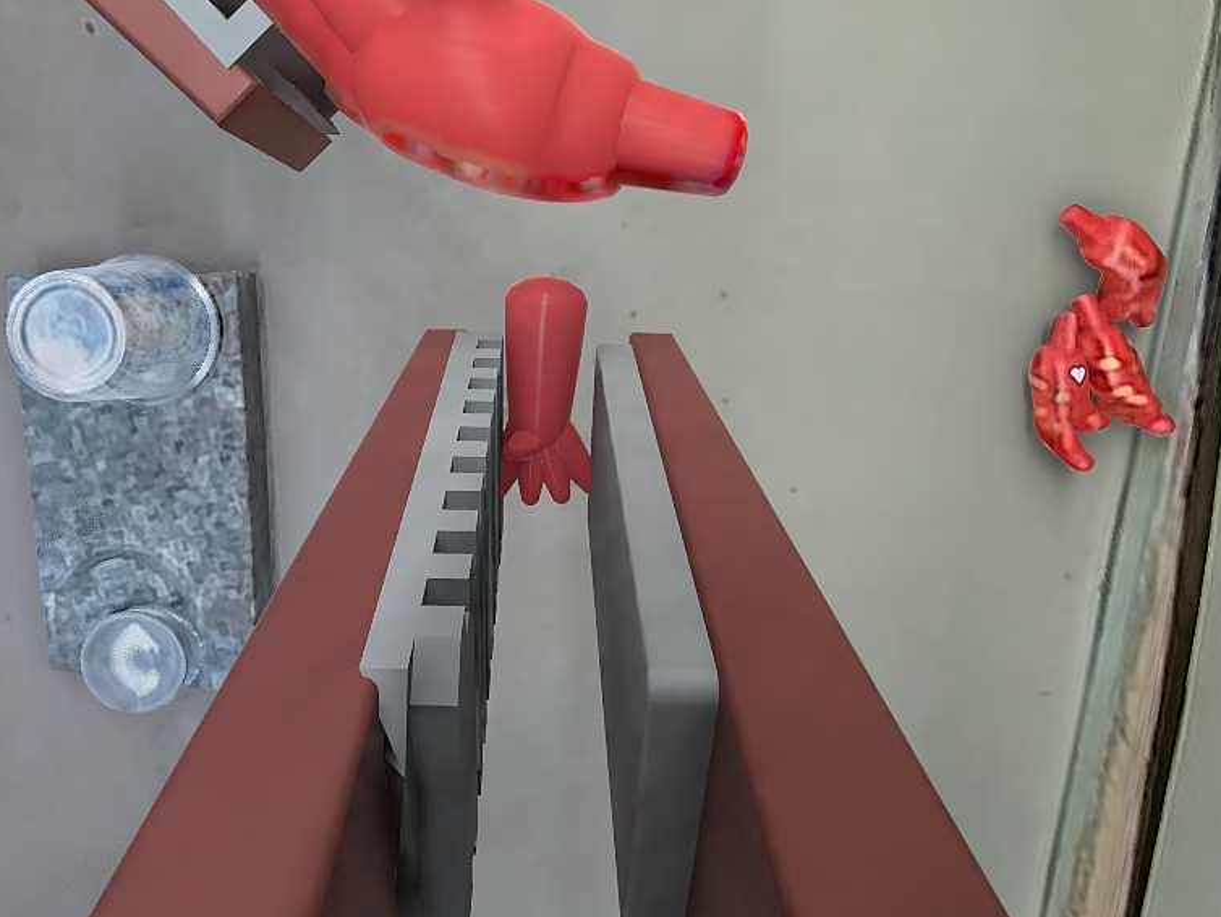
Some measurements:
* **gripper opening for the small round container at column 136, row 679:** 2.8 centimeters.
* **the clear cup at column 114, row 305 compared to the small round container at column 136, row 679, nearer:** The clear cup.
